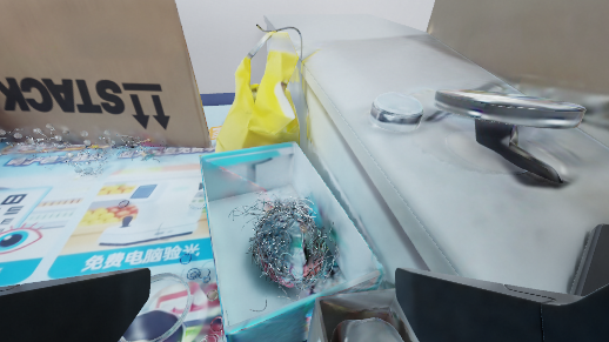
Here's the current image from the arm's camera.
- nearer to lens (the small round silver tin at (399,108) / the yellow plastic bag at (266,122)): The small round silver tin
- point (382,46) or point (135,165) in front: Point (135,165)
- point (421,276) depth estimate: 7.7 cm
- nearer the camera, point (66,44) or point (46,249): Point (46,249)
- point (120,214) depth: 44.5 cm
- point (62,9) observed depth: 43.0 cm
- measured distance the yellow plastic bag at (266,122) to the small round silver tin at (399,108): 24.0 cm
